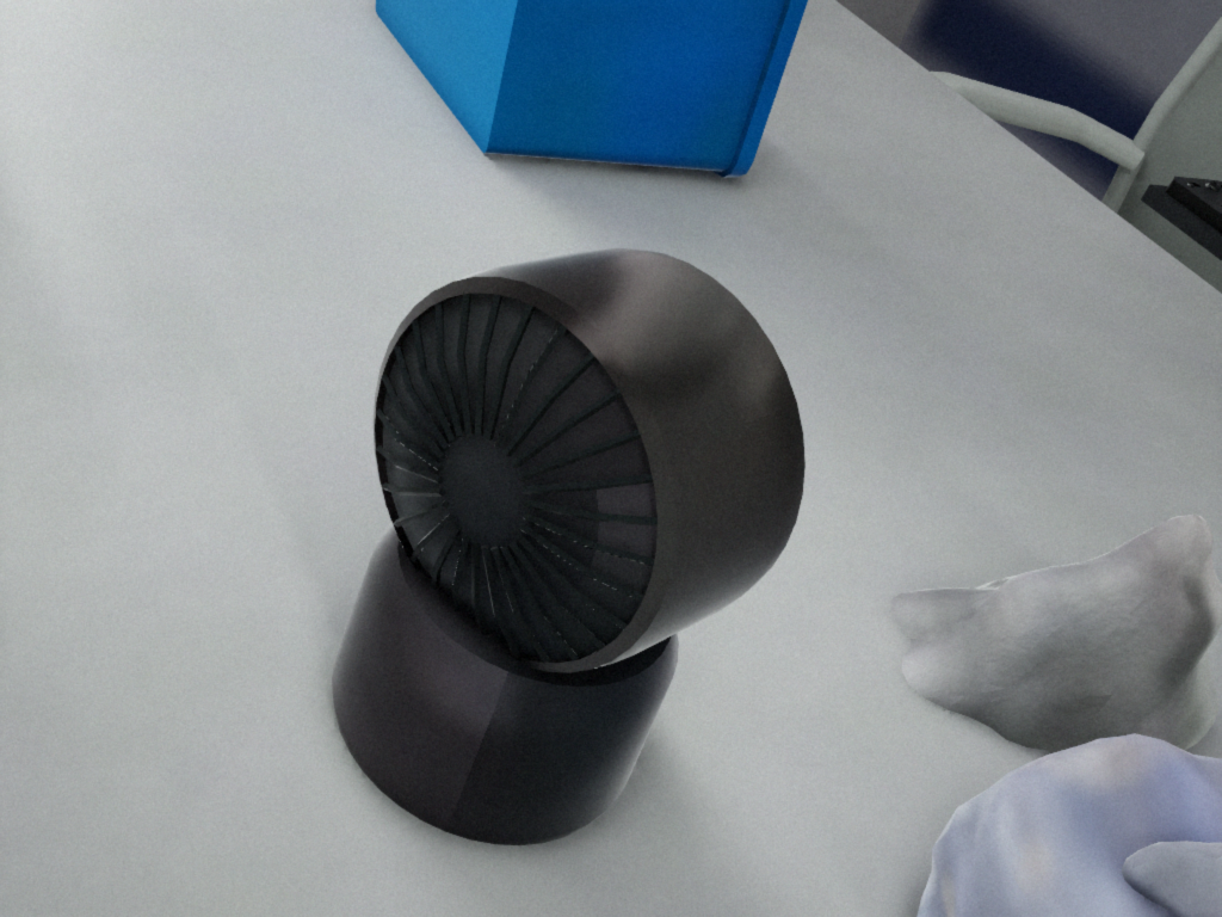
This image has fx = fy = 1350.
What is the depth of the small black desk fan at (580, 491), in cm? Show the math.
True size ≈ 14.3 cm
Opposite edges: (527, 845), (618, 248)
Size in pixels = √((618 - 527)² + (845 - 248)²) = 604 px
Distance from the camera = focal length × true size / size in pixels = 1350 × 14.3 / 604 = 32.0 cm
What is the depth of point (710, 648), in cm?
40.7
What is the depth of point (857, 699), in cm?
41.0
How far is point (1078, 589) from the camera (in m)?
0.42
